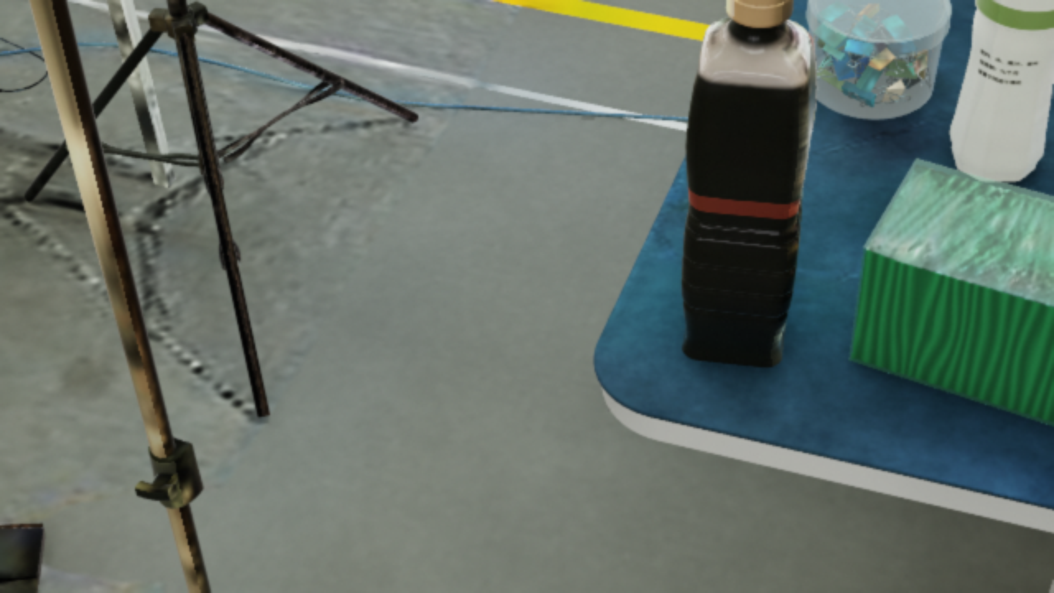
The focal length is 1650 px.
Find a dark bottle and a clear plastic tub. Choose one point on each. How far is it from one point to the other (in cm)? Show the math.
Dark bottle: at (730, 201), depth ≈ 93.5 cm
Clear plastic tub: at (911, 81), depth ≈ 117.7 cm
Offset in the image plane ≈ 18.7 cm
Depth offset = 117.7 - 93.5 = 24.2 cm
Straight-line distance = √(offset in the image plane² + depth offset²) = √(18.7² + 24.2²) = 30.6 cm
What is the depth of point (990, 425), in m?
0.98
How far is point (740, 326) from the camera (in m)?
1.00
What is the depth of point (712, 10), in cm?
257.7
